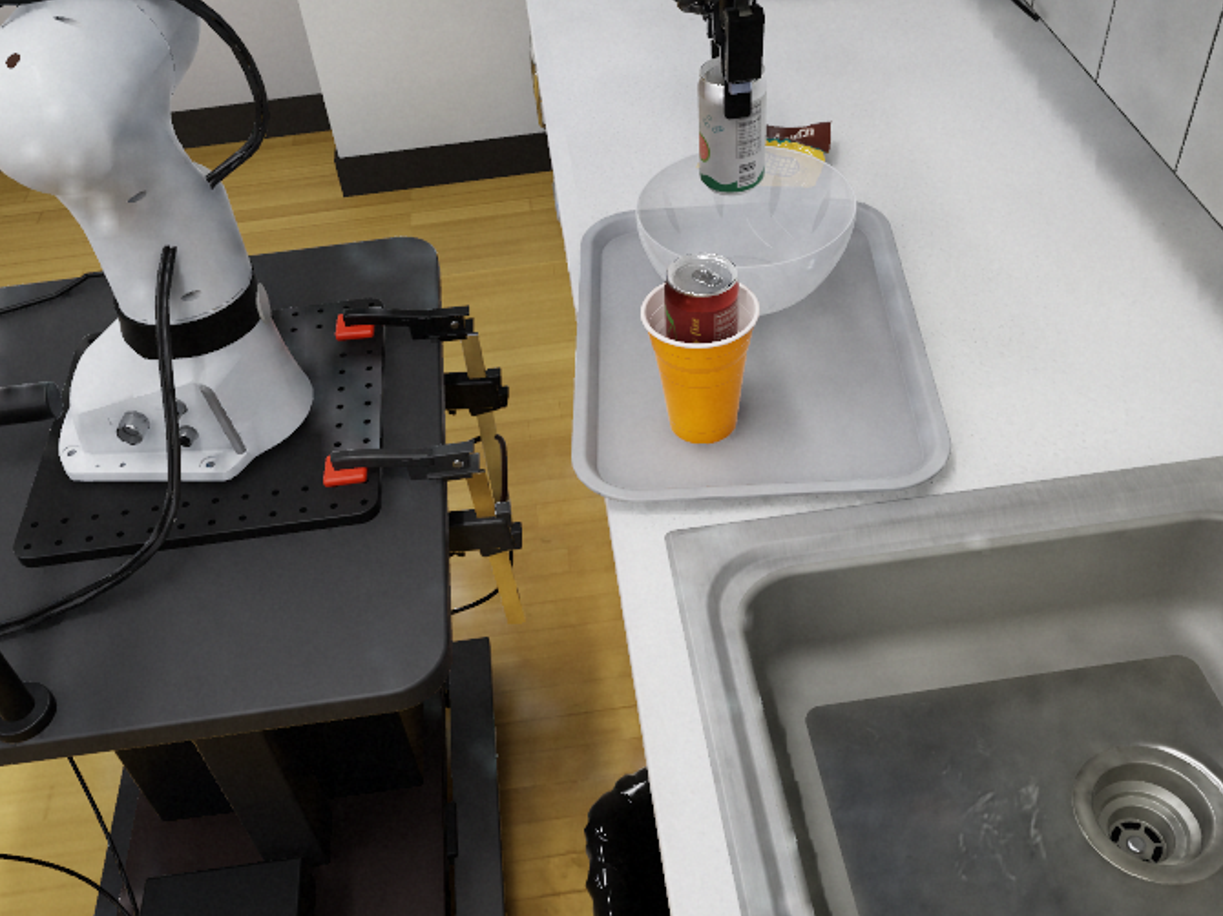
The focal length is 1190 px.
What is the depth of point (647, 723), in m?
0.81
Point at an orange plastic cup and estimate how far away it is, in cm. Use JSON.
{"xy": [710, 371], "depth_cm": 91.6}
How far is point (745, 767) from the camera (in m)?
0.77
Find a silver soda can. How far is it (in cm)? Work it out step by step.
Position in the image: (729, 174)
Edges: (699, 125), (766, 125)
Apparent span = 766 - 699 = 67 px
Physical span ≈ 5.7 cm
Depth = focal length · physical span / apparent span = 1190 · 5.7 / 67 = 101.2 cm
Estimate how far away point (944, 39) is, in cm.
146.0
